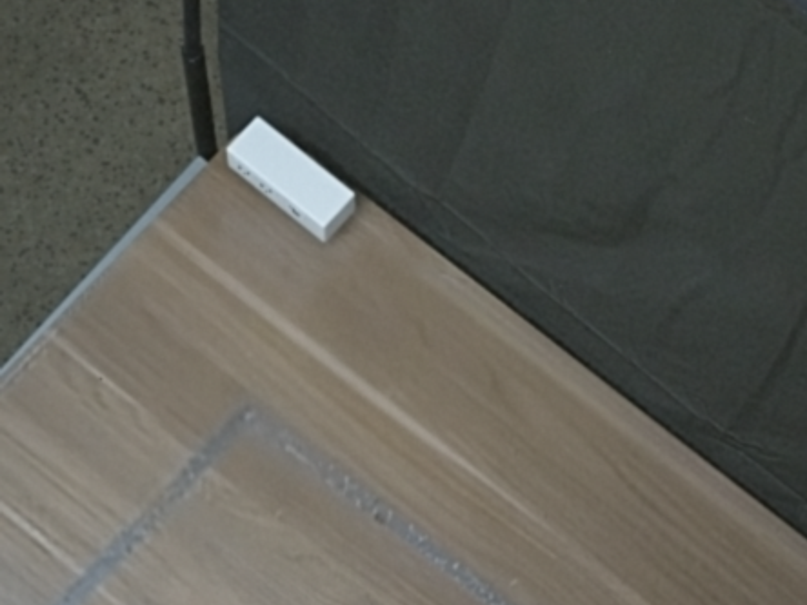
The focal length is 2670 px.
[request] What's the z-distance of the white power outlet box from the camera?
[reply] 2.76 m.
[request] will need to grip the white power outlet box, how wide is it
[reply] 0.06 m.
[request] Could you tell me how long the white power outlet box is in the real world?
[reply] 0.14 m.
